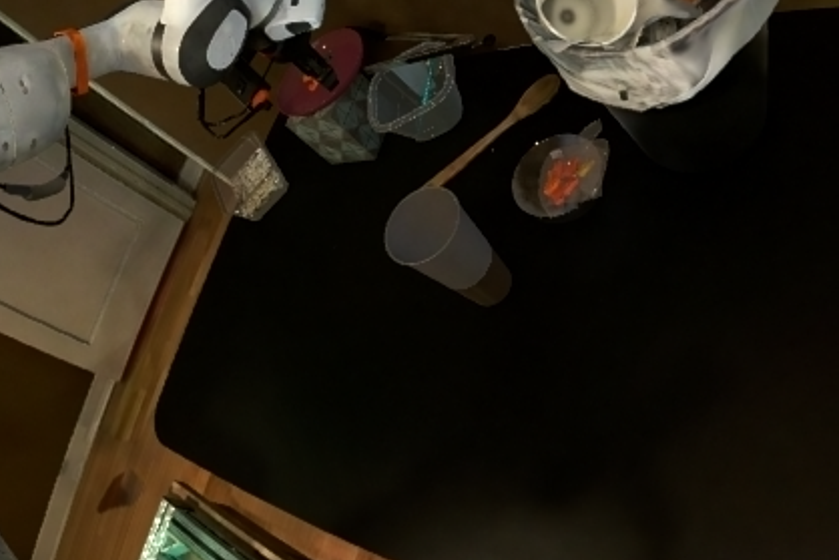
the translucent plastic cup near (434, 215) depth value: 742 mm
the trash bin near (711, 109) camera range: 569 mm
the translucent plastic cup near (434, 215) - width: 84 mm
